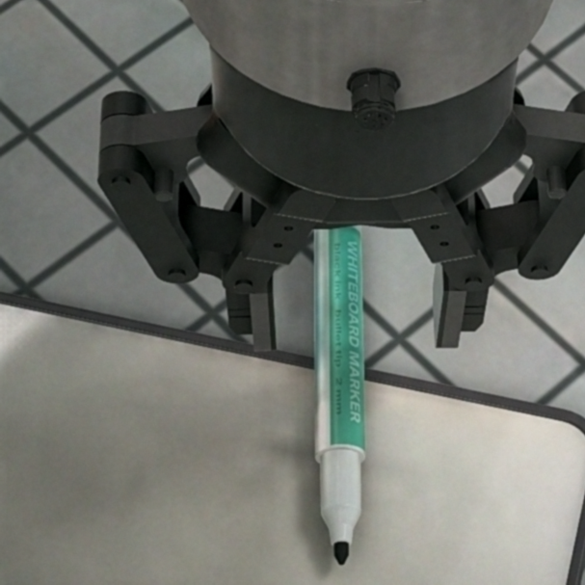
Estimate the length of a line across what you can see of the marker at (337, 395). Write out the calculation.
True size: about 1.5 cm
Opposite edges: (315, 396), (364, 395)
Size in pixels = sqrt((364 - 315)^2 + (396 - 395)^2) = 49 px
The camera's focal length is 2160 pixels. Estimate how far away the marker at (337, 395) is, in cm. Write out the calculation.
Distance from the camera = focal length * true size / size in pixels = 2160 * 1.5 / 49 = 66.1 cm
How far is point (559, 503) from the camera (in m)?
0.661
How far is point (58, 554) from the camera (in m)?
0.642
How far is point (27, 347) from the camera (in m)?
0.677
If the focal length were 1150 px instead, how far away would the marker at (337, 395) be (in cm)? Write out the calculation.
Distance from the camera = focal length * true size / size in pixels = 1150 * 1.5 / 49 = 35.2 cm
